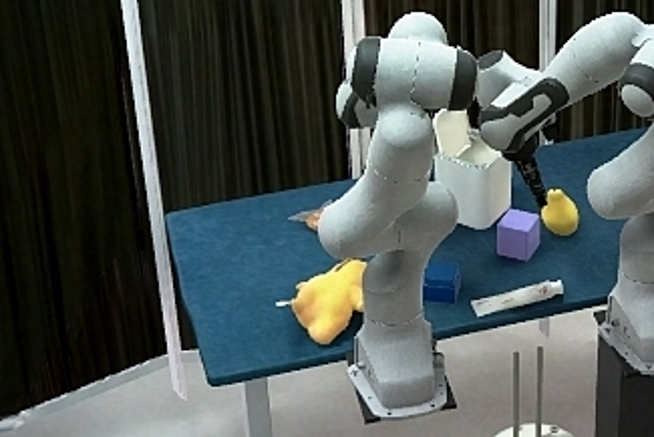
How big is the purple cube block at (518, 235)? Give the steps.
Actual span ~ 10.6 cm
Opposite edges: (518, 209), (518, 259)
Apparent span = 259 - 209 = 50 px
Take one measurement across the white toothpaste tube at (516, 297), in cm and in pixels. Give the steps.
Actual span ~ 15.9 cm
Opposite edges: (475, 309), (551, 288)
Apparent span = sqrt((551 - 475)**2 + (309 - 288)**2) = 79 px
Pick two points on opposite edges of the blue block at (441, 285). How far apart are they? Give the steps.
Actual span ~ 8.1 cm
Opposite edges: (440, 301), (444, 262)
Apparent span = sqrt((444 - 440)**2 + (301 - 262)**2) = 39 px
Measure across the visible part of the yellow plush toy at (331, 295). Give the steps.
Actual span ~ 10.4 cm
Opposite edges: (315, 276), (350, 317)
Apparent span = sqrt((350 - 315)**2 + (317 - 276)**2) = 54 px
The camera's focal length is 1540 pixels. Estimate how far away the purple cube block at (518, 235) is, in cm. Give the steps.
Distance = focal length * actual span / apparent span = 1540 * 10.6 / 50 = 326.5 cm
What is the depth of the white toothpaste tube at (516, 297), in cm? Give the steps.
Distance = focal length * actual span / apparent span = 1540 * 15.9 / 79 = 309.9 cm
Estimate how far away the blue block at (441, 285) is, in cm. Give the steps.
Distance = focal length * actual span / apparent span = 1540 * 8.1 / 39 = 319.8 cm
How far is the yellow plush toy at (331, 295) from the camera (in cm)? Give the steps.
Distance = focal length * actual span / apparent span = 1540 * 10.4 / 54 = 296.6 cm
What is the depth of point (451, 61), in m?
2.526
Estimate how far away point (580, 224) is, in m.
3.360
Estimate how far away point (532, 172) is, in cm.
302.7
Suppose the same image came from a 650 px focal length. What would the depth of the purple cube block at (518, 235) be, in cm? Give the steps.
Distance = focal length * actual span / apparent span = 650 * 10.6 / 50 = 137.8 cm
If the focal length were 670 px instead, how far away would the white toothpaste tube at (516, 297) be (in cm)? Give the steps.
Distance = focal length * actual span / apparent span = 670 * 15.9 / 79 = 134.8 cm
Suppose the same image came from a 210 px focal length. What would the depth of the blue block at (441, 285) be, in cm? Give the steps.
Distance = focal length * actual span / apparent span = 210 * 8.1 / 39 = 43.6 cm
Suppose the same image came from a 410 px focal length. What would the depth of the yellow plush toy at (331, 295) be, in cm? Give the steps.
Distance = focal length * actual span / apparent span = 410 * 10.4 / 54 = 79.0 cm
